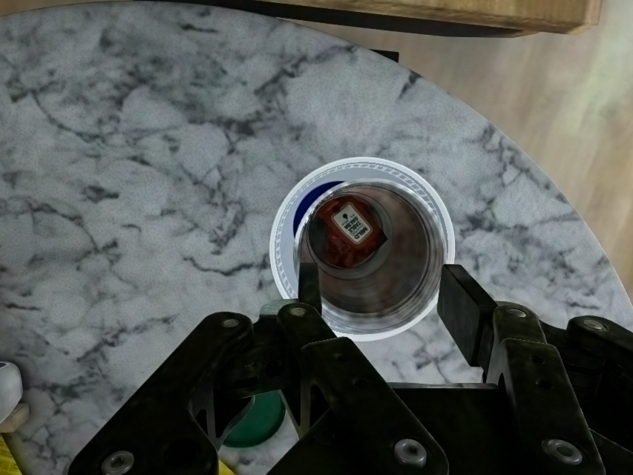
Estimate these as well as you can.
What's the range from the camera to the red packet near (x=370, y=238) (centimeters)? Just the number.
37.5
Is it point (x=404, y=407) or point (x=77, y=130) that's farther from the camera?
point (x=77, y=130)
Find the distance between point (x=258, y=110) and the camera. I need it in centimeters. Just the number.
38.9
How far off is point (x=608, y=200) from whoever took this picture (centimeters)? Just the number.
119.8
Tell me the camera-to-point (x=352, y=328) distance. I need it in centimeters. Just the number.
27.6
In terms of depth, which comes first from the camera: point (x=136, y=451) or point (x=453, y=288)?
point (x=136, y=451)
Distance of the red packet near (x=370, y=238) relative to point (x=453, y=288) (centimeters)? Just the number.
22.0
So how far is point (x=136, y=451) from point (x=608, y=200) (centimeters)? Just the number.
140.1
